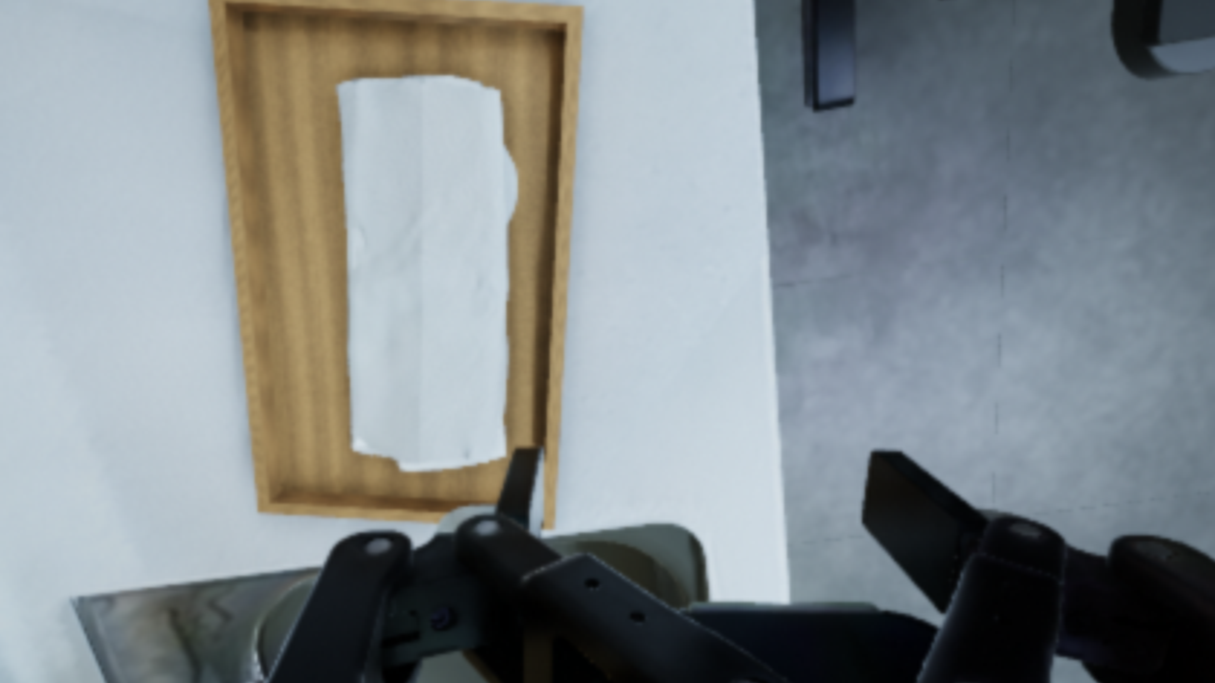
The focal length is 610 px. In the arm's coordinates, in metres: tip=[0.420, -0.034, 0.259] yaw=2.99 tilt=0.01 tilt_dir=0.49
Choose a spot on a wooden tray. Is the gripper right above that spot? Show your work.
Wooden tray: at (562, 285)
Going straight down, the gripper lands at: (633, 310)
Offset right in the image ≈ -0.043 m
Offset up in the image ≈ 0.019 m
Image right, in the arm's axes = (cos(yaw), sin(yaw)) = (cos(2.99), sin(2.99)) = (-0.989, 0.151)
Image up, in the arm's axes = (-sin(yaw), cos(yaw)) = (-0.151, -0.989)
Move = offset right × image right + offset up × image up = -0.043 × (-0.989, 0.151) + 0.019 × (-0.151, -0.989) = (0.040, -0.025) m
Goal = tip + move = (0.420, -0.034) + (0.040, -0.025) = (0.460, -0.059) m
Length of the move = √(0.040² + (-0.025)²) = 0.047 m
Lined up (within 0.02 m)? 0.047 ≥ 0.02, so no
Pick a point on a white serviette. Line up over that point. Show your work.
White serviette: at (449, 154)
Going straight down, the gripper lands at: (633, 310)
Offset right in the image ≈ -0.103 m
Offset up in the image ≈ 0.089 m
Image right, in the arm's axes = (cos(yaw), sin(yaw)) = (cos(2.99), sin(2.99)) = (-0.989, 0.151)
Image up, in the arm's axes = (-sin(yaw), cos(yaw)) = (-0.151, -0.989)
Move = offset right × image right + offset up × image up = -0.103 × (-0.989, 0.151) + 0.089 × (-0.151, -0.989) = (0.088, -0.104) m
Goal = tip + move = (0.420, -0.034) + (0.088, -0.104) = (0.508, -0.138) m
Length of the move = √(0.088² + (-0.104)²) = 0.136 m
Lined up already (within 0.02 m)? 0.136 ≥ 0.02, so no
